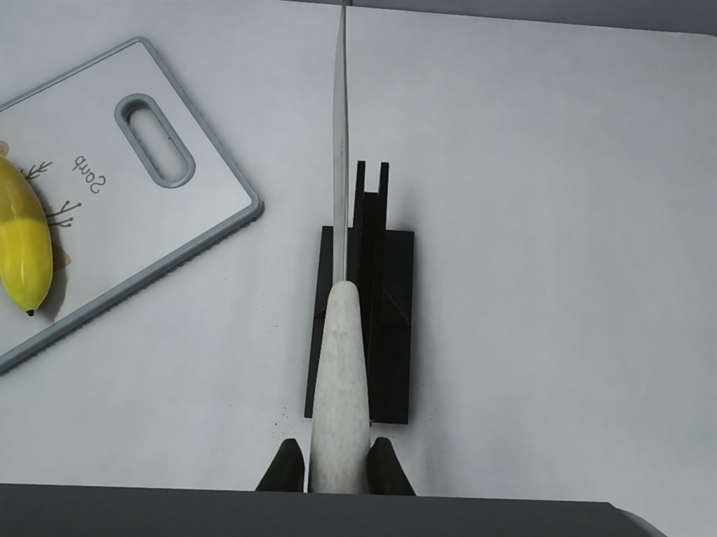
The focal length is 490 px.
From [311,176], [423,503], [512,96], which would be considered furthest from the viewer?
[512,96]

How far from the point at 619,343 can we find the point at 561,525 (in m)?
0.42

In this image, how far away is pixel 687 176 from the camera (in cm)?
44.1

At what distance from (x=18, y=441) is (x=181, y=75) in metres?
0.34

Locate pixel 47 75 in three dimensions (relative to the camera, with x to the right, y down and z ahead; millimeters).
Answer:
(-299, -186, 466)

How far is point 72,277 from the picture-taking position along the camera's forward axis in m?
0.39

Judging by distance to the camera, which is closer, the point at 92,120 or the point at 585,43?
the point at 92,120

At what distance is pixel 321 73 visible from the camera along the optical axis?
0.47 meters

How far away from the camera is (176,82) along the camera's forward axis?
45.2cm

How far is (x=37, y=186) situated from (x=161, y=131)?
0.11 m

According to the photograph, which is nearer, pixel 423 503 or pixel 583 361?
pixel 423 503

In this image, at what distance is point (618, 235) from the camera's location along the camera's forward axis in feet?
1.39

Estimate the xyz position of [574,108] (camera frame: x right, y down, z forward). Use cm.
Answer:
(20.5, -15.2, 46.2)

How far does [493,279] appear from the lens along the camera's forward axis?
409 millimetres

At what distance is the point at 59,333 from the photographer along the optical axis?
38.3cm

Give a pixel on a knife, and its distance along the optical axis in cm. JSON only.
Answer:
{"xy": [349, 433], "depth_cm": 13.7}

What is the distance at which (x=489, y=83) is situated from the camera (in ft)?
1.54

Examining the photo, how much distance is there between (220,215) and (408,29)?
0.27m
